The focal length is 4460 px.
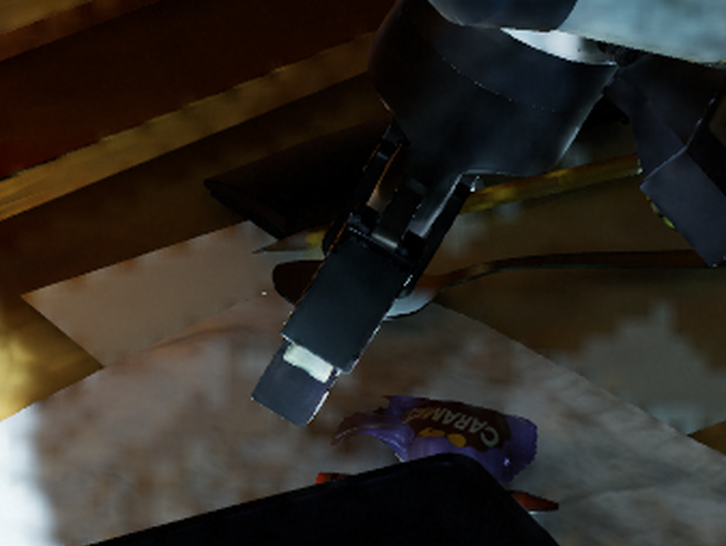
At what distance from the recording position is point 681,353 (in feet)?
5.37

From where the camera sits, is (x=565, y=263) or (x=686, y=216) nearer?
(x=686, y=216)

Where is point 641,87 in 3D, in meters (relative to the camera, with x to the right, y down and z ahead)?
(0.090, -0.060, 1.441)

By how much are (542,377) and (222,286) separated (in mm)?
136

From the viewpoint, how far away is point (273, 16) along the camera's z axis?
183.1 cm

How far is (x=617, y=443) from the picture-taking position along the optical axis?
5.179 ft

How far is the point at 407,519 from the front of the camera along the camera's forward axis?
1.47 m

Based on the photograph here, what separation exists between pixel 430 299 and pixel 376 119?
0.14m

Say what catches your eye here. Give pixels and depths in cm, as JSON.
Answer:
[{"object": "spoon", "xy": [407, 306], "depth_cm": 165.6}]

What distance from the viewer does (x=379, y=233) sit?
144.9cm

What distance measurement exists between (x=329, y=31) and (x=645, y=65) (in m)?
0.38

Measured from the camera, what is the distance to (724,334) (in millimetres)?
1647

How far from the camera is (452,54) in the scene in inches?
56.84

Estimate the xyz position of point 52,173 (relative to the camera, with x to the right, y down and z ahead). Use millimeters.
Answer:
(-120, -39, 1728)

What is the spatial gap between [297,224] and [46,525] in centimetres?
21.3

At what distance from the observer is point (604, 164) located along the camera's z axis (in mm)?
1742
